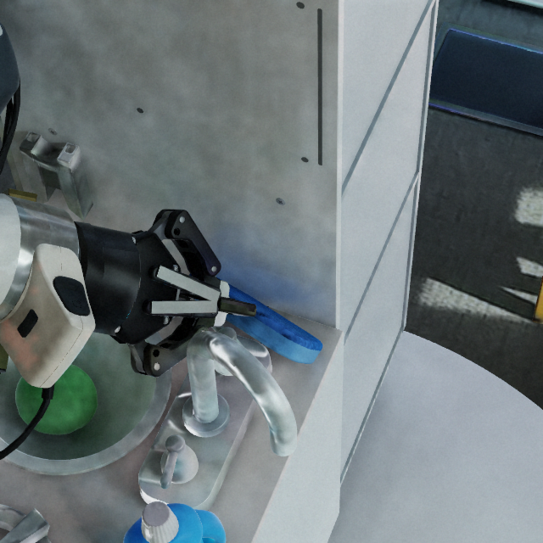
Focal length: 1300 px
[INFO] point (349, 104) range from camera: 907 mm
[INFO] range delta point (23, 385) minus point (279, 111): 190 mm
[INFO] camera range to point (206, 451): 1001 mm
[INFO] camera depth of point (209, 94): 893 mm
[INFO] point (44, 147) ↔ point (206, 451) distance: 269 mm
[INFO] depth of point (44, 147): 1018 mm
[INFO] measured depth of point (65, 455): 1080 mm
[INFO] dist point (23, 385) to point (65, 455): 68 mm
